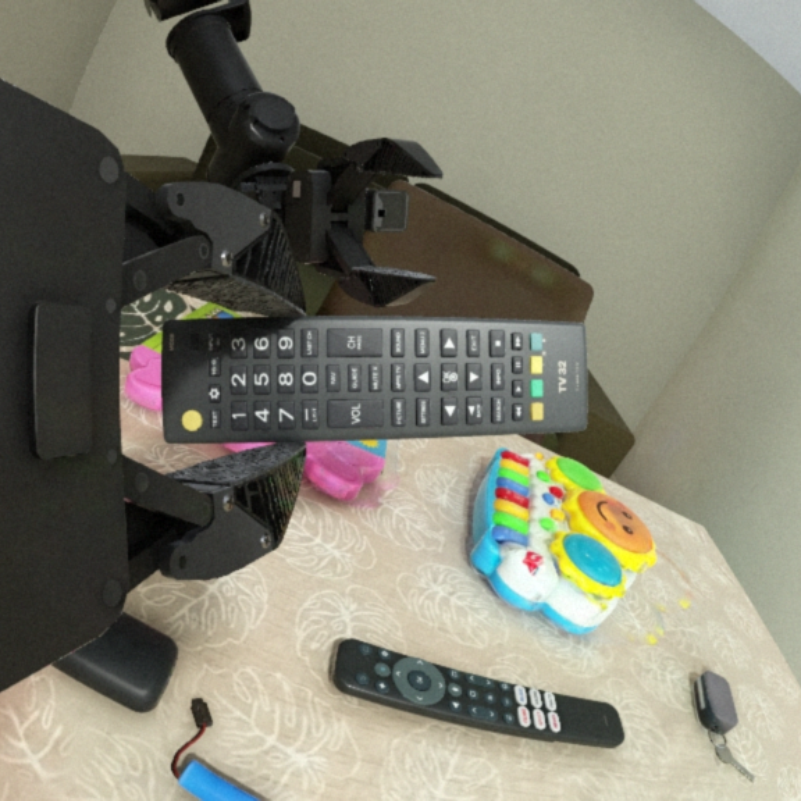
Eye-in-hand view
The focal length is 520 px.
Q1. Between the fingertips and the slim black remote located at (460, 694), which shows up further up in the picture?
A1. the fingertips

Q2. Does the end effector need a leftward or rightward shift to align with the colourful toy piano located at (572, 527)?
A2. right

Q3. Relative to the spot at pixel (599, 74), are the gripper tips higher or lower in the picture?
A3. lower

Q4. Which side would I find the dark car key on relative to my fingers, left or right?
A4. right

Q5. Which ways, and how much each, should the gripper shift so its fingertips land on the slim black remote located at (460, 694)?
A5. right 2.2 inches; down 7.4 inches; forward 3.1 inches

